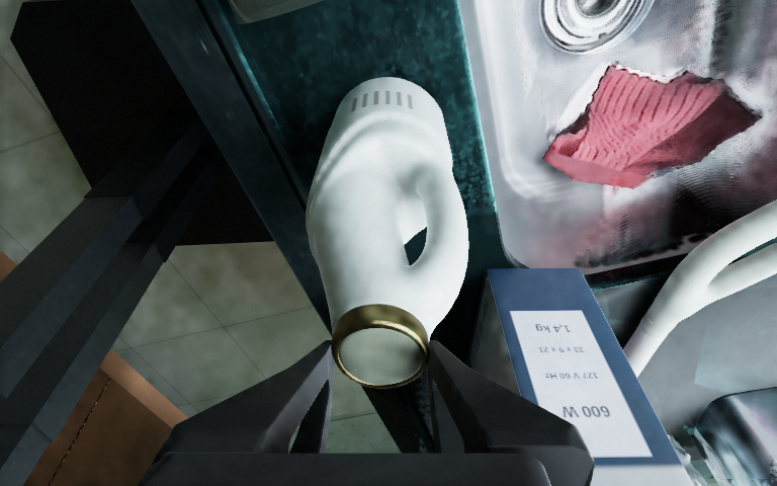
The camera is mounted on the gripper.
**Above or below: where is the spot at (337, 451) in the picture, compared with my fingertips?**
Below.

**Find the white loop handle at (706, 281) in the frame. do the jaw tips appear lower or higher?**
Lower.

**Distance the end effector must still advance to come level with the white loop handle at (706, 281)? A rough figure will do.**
Roughly 8 in.

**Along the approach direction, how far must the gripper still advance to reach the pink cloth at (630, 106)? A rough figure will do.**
Roughly 13 in.

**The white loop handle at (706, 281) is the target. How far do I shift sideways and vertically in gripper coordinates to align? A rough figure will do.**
Right 11 in / down 3 in.

